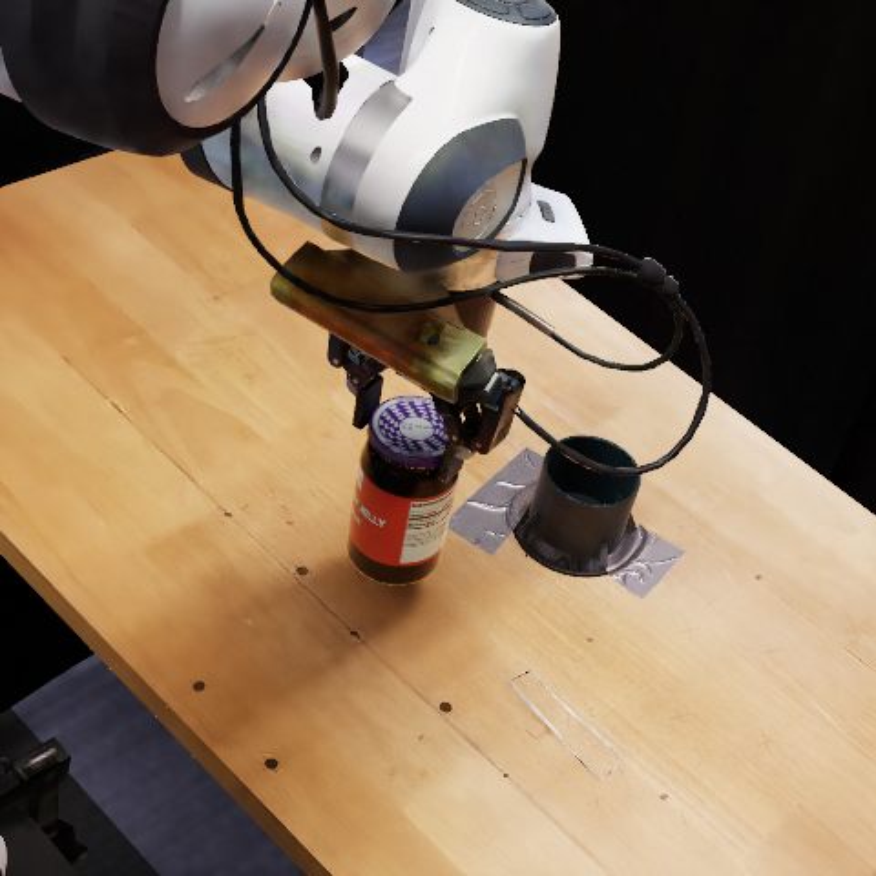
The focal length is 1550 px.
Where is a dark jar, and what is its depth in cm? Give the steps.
Pixel: (384, 506)
Opposite edges: (352, 506), (448, 526)
Apparent size = sqrt((448 - 352)^2 + (526 - 506)^2) = 98 px
True size: about 7.1 cm
Depth = focal length * true size / apparent size = 1550 * 7.1 / 98 = 112.3 cm
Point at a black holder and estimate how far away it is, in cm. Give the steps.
Pixel: (586, 533)
Opposite edges: (480, 488), (671, 544)
Apparent size = sqrt((671 - 480)^2 + (544 - 488)^2) = 199 px
True size: about 16.5 cm
Depth = focal length * true size / apparent size = 1550 * 16.5 / 199 = 128.5 cm
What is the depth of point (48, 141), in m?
1.50
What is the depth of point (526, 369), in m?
1.41
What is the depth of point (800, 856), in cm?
109.1
